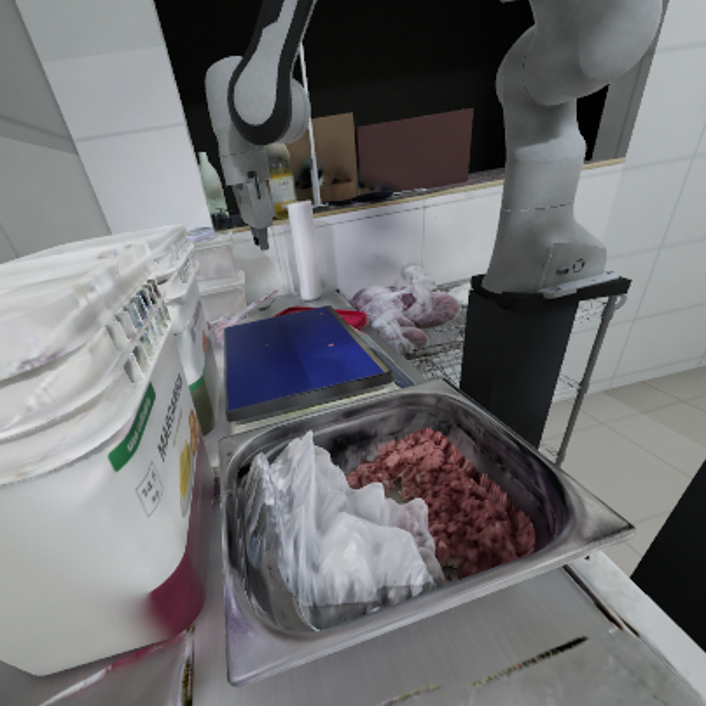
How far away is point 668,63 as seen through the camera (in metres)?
1.434

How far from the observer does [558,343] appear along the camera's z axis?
0.740m

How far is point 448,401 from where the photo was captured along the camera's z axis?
0.445 m

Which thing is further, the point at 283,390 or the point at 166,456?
the point at 283,390

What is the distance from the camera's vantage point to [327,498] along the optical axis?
301 mm

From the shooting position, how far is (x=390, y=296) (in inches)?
44.73

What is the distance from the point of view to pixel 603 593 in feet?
1.039

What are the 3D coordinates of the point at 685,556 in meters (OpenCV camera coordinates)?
(0.353, 0.233, 0.398)

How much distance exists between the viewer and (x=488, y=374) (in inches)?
30.15

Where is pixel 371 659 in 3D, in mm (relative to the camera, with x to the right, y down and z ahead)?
(12, 269, 264)

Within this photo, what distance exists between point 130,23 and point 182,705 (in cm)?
138.5

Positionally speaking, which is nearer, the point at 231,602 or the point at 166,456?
the point at 231,602

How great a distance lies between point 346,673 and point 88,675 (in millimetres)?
238

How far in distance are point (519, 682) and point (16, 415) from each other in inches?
15.40

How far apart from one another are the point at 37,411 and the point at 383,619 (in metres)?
0.248

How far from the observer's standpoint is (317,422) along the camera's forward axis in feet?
1.397

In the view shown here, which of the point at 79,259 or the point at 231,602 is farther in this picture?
the point at 79,259
